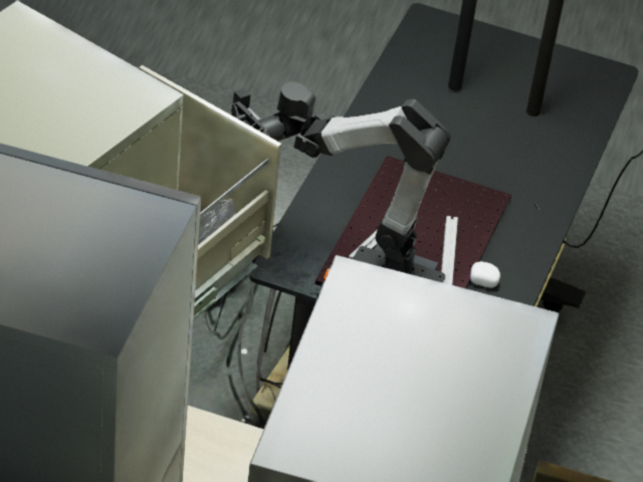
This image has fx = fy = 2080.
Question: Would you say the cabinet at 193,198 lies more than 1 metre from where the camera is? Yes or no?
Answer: yes

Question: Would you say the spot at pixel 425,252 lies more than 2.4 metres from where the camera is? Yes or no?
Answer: yes

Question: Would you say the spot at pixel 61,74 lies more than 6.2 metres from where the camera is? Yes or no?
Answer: no

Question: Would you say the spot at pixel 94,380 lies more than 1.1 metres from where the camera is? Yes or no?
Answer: yes

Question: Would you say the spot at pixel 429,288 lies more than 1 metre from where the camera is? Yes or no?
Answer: yes

